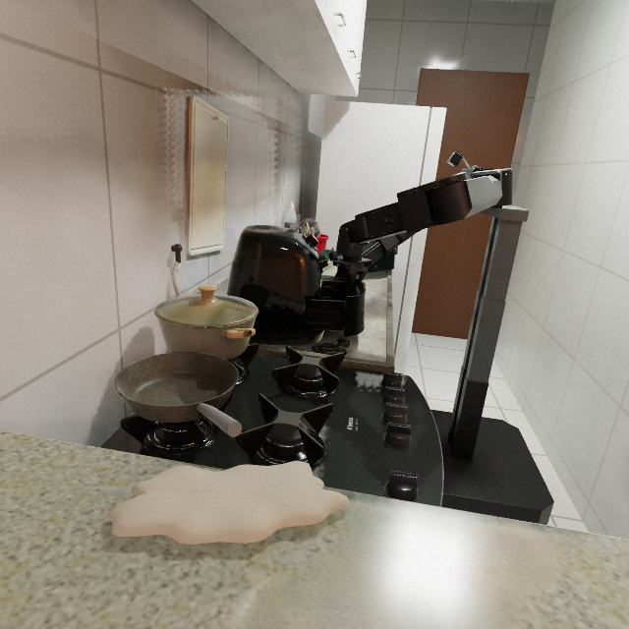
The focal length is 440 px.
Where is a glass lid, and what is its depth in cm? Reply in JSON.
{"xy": [200, 308], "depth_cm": 90.6}
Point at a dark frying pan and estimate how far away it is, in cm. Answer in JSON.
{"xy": [208, 378], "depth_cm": 83.5}
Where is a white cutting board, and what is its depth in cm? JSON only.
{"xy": [212, 134], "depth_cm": 118.7}
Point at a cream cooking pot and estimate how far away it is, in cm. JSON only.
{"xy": [180, 338], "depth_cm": 87.8}
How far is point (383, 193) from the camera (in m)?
2.316
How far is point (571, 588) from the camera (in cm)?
39.2
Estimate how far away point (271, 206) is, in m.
1.928
